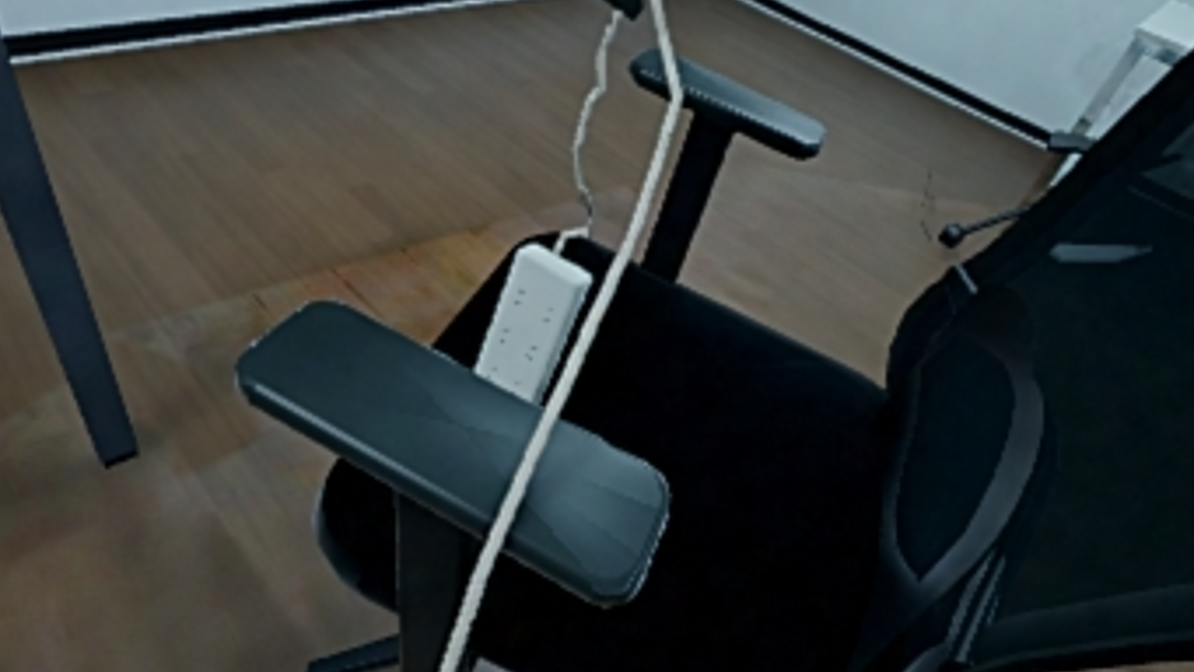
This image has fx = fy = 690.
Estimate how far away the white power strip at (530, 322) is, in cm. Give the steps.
Real size ≈ 7.5 cm
Endpoints: (497, 309), (566, 337)
Size in the image = √((566 − 497)² + (337 − 309)²) = 74 px
Distance from the camera = focal length × real size / size in the image = 690 × 7.5 / 74 = 69.9 cm
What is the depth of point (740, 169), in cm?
236.0
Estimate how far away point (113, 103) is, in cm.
185.4
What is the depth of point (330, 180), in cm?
180.9
